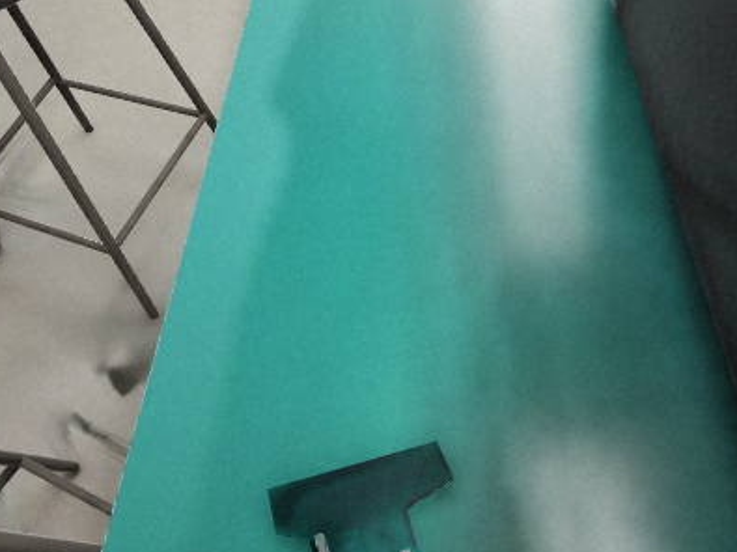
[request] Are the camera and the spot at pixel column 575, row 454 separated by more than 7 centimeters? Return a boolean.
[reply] true
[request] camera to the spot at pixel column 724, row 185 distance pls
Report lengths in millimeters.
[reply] approx. 184 millimeters
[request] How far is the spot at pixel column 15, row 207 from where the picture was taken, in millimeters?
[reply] approx. 1381 millimeters
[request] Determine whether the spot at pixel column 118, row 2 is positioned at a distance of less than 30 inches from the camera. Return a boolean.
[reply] false
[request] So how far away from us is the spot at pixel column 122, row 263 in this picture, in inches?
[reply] approx. 43.7 inches
